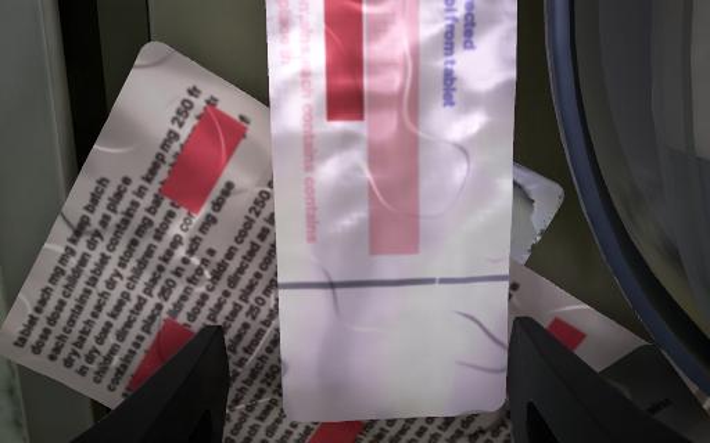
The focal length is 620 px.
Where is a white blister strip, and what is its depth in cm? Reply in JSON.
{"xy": [364, 256], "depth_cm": 11.0}
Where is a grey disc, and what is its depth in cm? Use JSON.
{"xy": [613, 242], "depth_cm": 9.6}
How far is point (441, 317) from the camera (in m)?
0.113
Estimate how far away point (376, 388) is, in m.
0.115
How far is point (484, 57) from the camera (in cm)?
10.5
